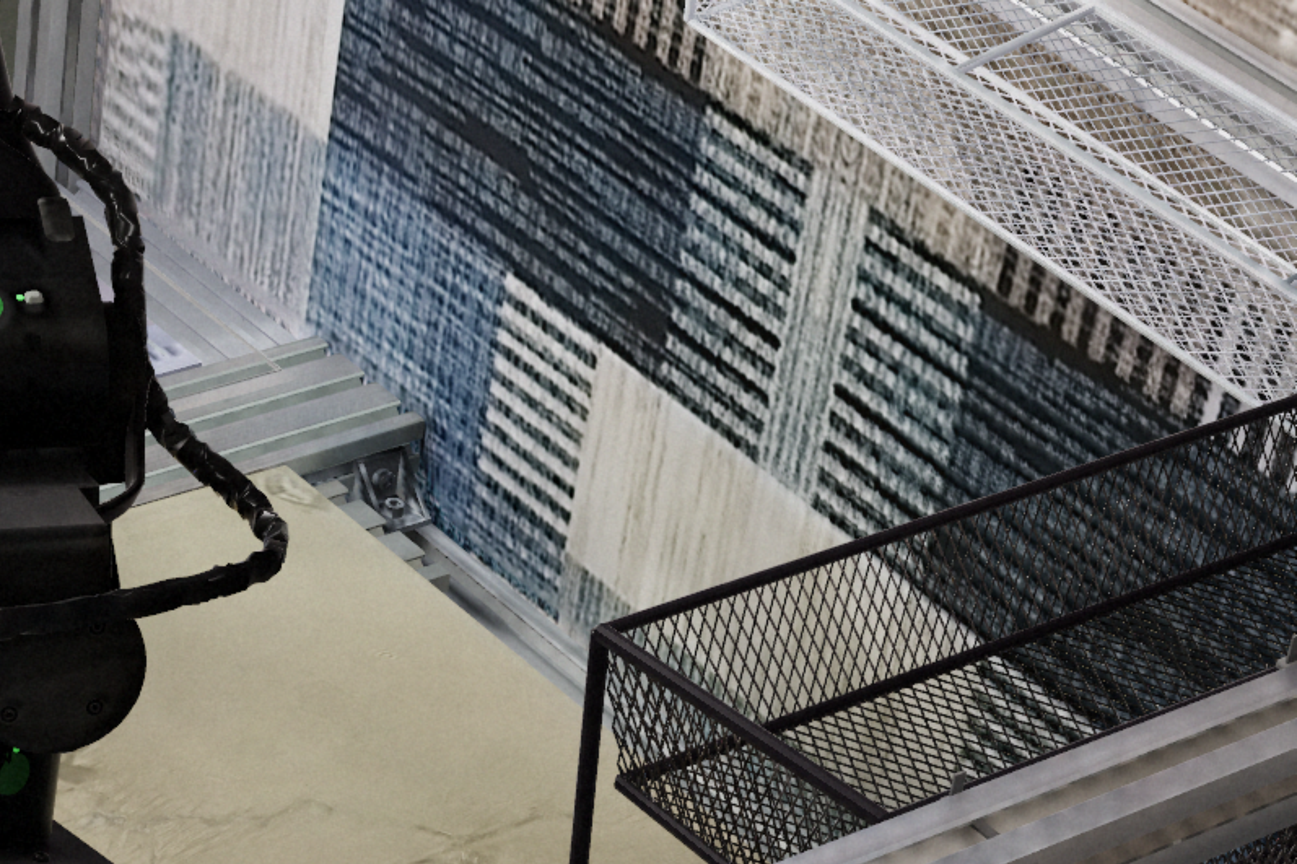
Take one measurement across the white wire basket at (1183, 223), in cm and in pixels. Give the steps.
Real size ≈ 9.4 cm
Opposite edges: (974, 220), (1117, 11)
Apparent size = √((1117 − 974)² + (220 − 11)²) = 253 px
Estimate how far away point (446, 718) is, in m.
1.76
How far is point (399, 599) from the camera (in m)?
1.83
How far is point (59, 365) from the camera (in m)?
1.30
